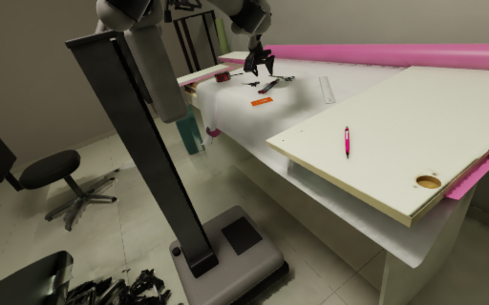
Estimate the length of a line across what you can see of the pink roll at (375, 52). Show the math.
Physical size ≈ 8.9 cm
Edges: (375, 43), (375, 65)
Apparent size = 65 − 43 = 22 px
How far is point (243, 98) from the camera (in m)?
1.069
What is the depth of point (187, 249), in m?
1.047
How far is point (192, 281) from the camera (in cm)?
109.7
